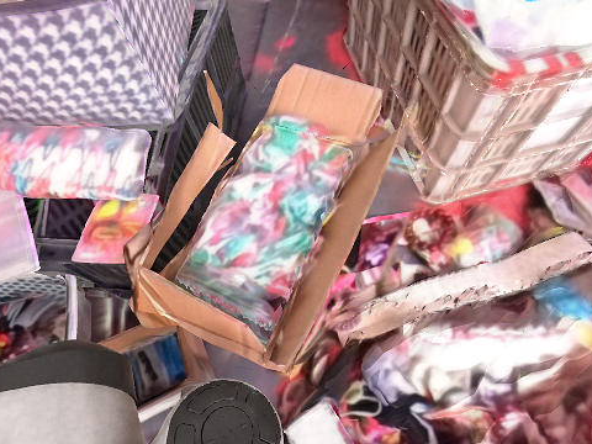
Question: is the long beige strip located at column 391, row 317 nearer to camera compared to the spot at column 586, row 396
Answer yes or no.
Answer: no

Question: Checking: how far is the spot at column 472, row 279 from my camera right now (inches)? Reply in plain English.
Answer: That's 20.4 inches.

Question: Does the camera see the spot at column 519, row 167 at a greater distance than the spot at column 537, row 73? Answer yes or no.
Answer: yes

